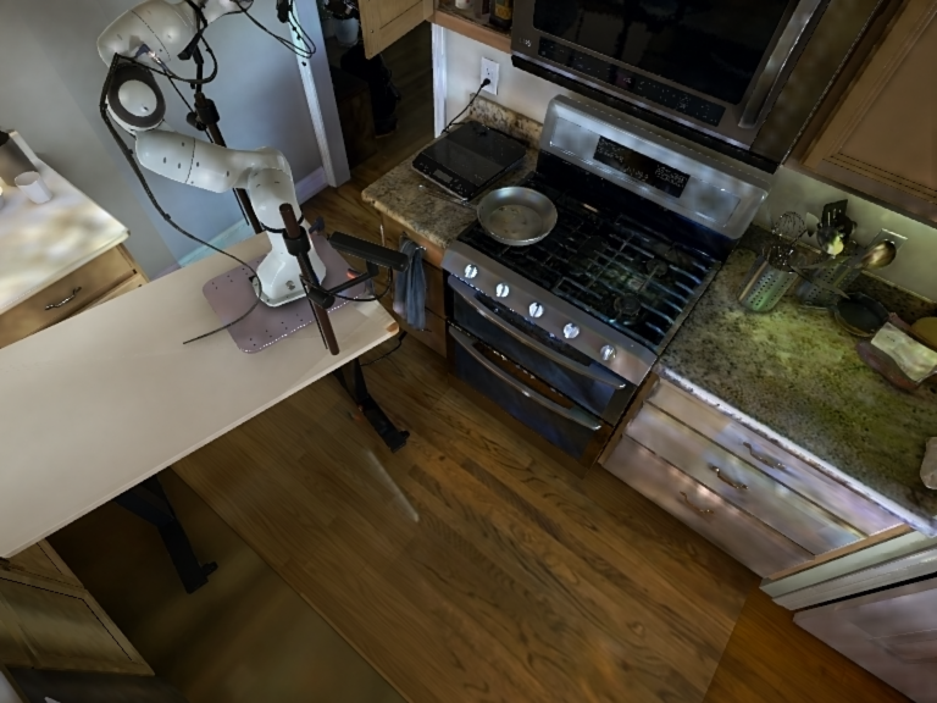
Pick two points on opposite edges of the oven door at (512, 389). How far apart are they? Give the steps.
True span: about 74.5 cm
Edges: (445, 344), (602, 449)
Span in the image = sqrt((602 - 445)^2 + (449 - 344)^2) = 189 px
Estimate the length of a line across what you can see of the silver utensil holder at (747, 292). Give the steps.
True span: about 12.0 cm
Edges: (750, 269), (782, 295)
Span in the image = sqrt((782 - 750)^2 + (295 - 269)^2) = 41 px
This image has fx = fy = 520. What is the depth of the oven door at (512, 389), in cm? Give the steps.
Distance = focal length * true span / span in the image = 520 * 74.5 / 189 = 205.0 cm
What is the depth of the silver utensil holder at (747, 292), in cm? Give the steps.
Distance = focal length * true span / span in the image = 520 * 12.0 / 41 = 152.2 cm
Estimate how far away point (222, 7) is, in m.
1.265
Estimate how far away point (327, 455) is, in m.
2.269
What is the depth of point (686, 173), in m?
1.596
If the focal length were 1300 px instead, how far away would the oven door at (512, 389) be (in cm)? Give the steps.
Distance = focal length * true span / span in the image = 1300 * 74.5 / 189 = 512.4 cm
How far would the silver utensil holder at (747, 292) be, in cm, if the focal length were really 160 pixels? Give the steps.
Distance = focal length * true span / span in the image = 160 * 12.0 / 41 = 46.8 cm
